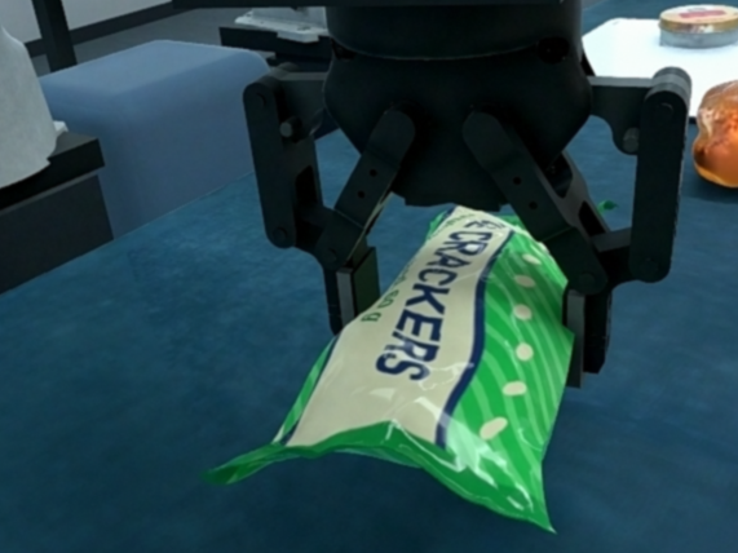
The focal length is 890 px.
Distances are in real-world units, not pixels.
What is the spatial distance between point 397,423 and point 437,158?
86 mm

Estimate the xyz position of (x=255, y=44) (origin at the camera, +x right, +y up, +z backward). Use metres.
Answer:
(-0.132, 0.270, -1.034)

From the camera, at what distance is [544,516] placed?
216 mm

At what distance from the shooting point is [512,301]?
28.3cm

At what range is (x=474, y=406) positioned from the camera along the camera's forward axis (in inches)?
9.58

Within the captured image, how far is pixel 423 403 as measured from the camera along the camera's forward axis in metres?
0.242

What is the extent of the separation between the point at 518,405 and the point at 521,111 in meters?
0.085

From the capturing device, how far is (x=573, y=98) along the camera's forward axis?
253mm

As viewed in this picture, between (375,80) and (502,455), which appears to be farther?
(375,80)

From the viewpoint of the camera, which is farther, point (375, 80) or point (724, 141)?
point (724, 141)

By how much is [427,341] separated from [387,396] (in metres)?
0.030

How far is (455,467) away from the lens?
0.230 m

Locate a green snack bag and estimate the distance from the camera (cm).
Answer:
(495, 315), 27.6 cm

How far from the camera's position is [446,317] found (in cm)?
27.8

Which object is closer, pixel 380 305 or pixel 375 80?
pixel 375 80

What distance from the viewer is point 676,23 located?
0.836 m

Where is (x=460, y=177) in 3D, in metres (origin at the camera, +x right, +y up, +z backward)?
(0.028, 0.031, -0.277)

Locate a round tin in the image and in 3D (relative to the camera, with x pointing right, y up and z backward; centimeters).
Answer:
(674, 41), at (28.9, 22.2, -84.6)

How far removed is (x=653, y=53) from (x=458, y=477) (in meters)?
0.709
